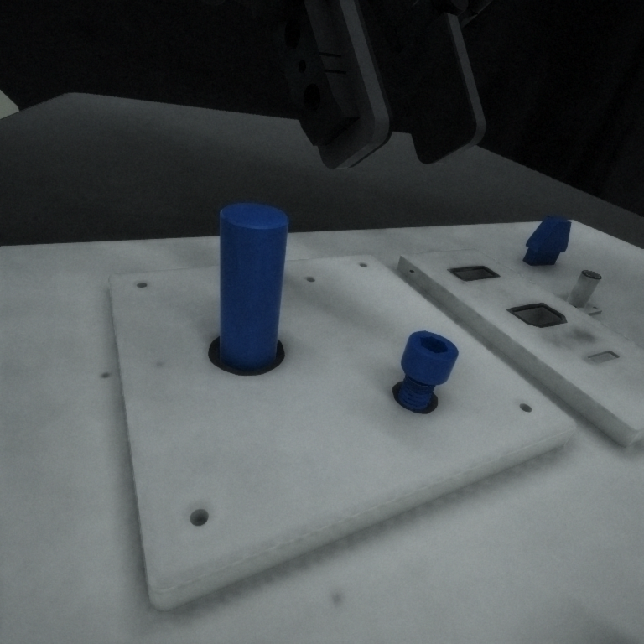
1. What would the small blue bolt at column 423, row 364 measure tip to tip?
0.8 in
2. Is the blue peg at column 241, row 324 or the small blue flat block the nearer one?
The blue peg
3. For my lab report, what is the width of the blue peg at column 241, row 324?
0.6 in
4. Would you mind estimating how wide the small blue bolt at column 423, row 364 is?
0.5 in
